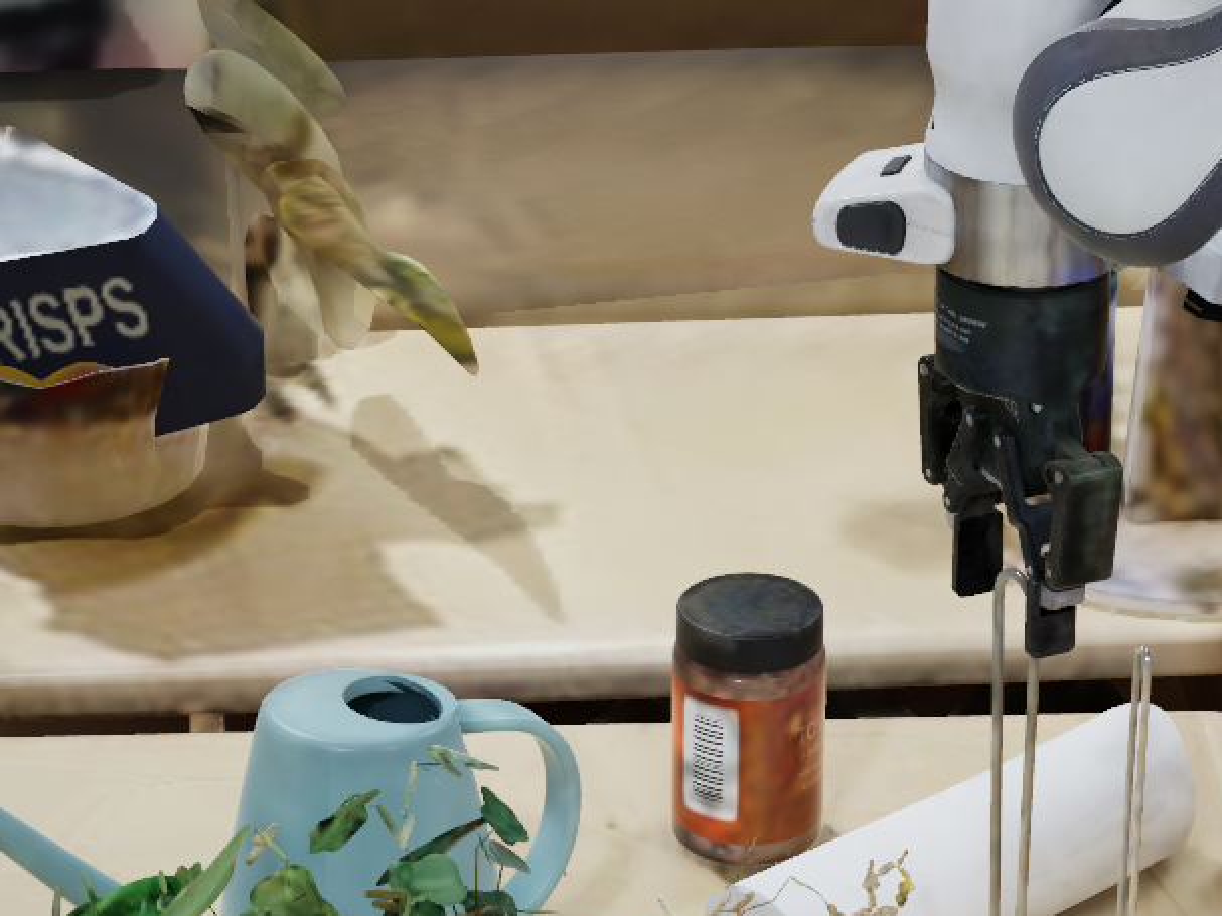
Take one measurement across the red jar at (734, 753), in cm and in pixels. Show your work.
Real size ≈ 7.5 cm
Endpoints: (672, 752), (825, 755)
Size in the image = √((825 - 672)² + (755 - 752)²) = 153 px
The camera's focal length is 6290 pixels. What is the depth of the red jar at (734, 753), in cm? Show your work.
Depth = focal length · real size / size in the image = 6290 · 7.5 / 153 = 308.3 cm
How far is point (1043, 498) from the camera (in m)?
4.156
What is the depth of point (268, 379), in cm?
436.5
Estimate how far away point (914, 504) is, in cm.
420.4
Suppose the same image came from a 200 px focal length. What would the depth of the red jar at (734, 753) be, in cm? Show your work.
Depth = focal length · real size / size in the image = 200 · 7.5 / 153 = 9.8 cm
